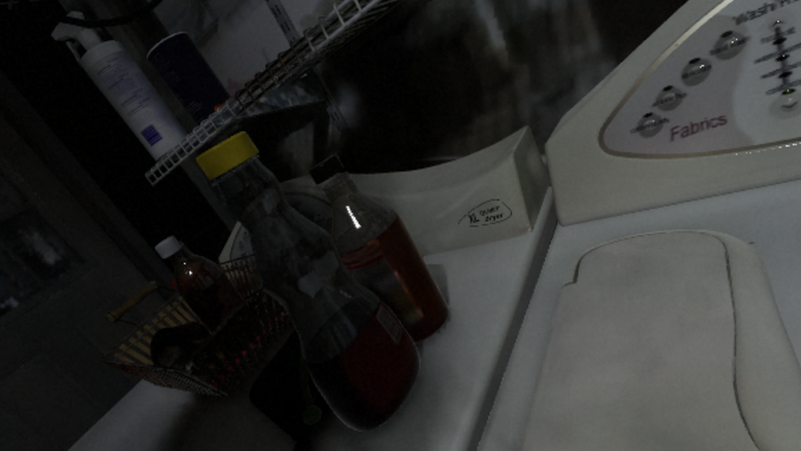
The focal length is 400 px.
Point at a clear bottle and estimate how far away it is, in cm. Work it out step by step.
Pixel: (334, 334)
Edges: (234, 167), (396, 410)
Size in the image = √((396 − 234)² + (410 − 167)²) = 292 px
Actual size ≈ 22.1 cm
Depth = focal length × actual size ÷ size in the image = 400 × 22.1 ÷ 292 = 30.3 cm
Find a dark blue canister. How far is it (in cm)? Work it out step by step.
Pixel: (201, 93)
Edges: (170, 90), (207, 63)
Size in the image = √((207 − 170)² + (90 − 63)²) = 46 px
Actual size ≈ 8.0 cm
Depth = focal length × actual size ÷ size in the image = 400 × 8.0 ÷ 46 = 69.6 cm
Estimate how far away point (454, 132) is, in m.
0.790
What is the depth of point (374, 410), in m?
0.318
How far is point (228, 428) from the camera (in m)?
0.454
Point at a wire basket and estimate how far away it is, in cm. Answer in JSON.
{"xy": [206, 367], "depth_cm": 46.1}
